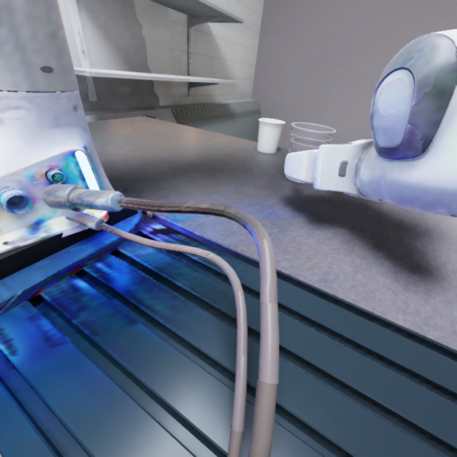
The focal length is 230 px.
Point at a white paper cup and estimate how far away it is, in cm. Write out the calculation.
Pixel: (270, 143)
Edges: (268, 153), (271, 118)
Apparent size = √((271 − 268)² + (153 − 118)²) = 35 px
True size ≈ 11.9 cm
Distance = focal length × true size / apparent size = 230 × 11.9 / 35 = 78.2 cm
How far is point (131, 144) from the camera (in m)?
0.679
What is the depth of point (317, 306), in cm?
25.0
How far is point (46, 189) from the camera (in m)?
0.238
